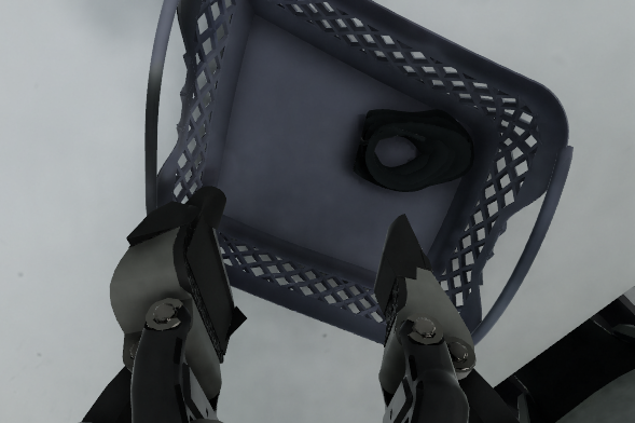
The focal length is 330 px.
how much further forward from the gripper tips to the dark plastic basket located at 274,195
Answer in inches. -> 3.8
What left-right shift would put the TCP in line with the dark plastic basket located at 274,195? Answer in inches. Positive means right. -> -0.8
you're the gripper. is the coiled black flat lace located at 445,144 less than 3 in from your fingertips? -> no
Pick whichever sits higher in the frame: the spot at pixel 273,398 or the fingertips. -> the fingertips
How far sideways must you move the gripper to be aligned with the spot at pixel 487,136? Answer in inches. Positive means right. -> +4.3
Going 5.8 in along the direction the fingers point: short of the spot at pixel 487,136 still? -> no
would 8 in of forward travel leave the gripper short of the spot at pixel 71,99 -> no
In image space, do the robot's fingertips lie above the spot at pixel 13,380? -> yes
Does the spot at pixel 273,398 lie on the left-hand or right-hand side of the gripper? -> left
